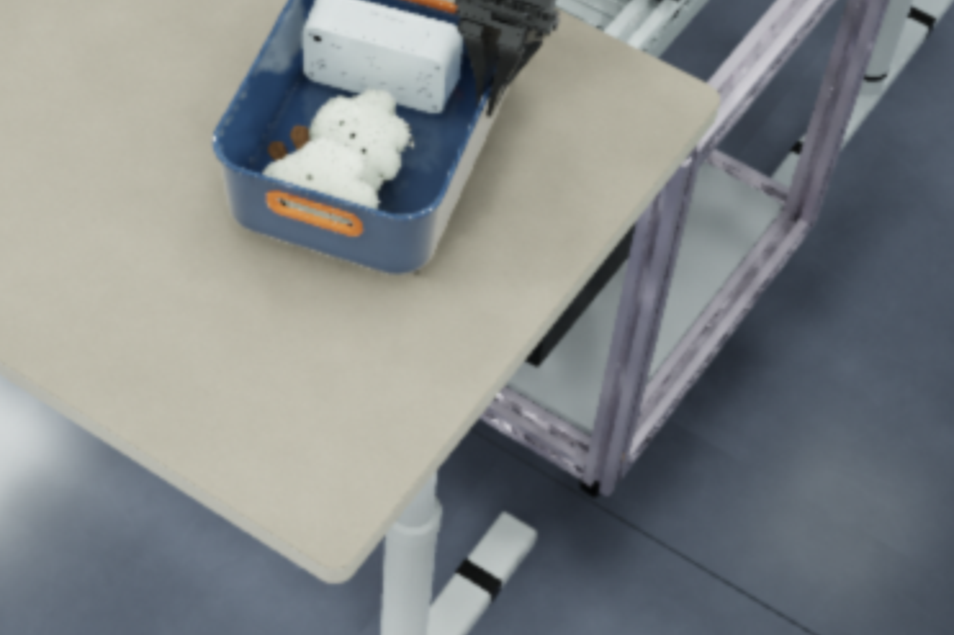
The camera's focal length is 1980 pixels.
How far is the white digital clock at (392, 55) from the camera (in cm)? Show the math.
Actual size: about 14.1 cm
Edge pixels: (303, 32), (460, 73)
Apparent size = sqrt((460 - 303)^2 + (73 - 32)^2) = 162 px
Distance from the camera = focal length * actual size / apparent size = 1980 * 14.1 / 162 = 172.3 cm
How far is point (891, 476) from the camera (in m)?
2.624
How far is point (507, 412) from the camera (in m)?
2.499
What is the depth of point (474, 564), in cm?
249.5
